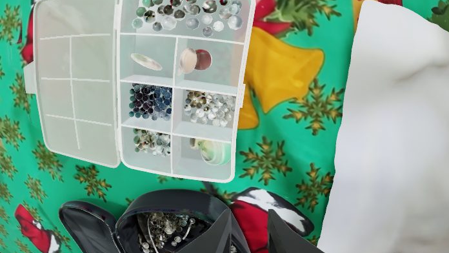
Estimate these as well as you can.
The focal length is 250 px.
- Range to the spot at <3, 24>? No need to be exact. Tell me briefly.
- Roughly 5 inches from the viewpoint.
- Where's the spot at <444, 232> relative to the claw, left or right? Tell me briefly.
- right
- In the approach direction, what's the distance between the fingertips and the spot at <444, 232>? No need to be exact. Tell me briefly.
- About 2 inches along the axis.
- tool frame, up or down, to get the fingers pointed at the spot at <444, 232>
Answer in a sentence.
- In the end effector's frame, the vertical direction toward the spot at <444, 232> is down.
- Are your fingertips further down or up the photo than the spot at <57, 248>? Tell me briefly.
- In the photo, the fingertips appear further up.
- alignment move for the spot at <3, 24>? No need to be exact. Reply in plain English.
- 10 inches to the left and 6 inches up in the gripper's frame.
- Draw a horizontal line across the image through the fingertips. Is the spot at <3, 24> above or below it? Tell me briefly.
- The spot at <3, 24> appears above the fingertips in the image.
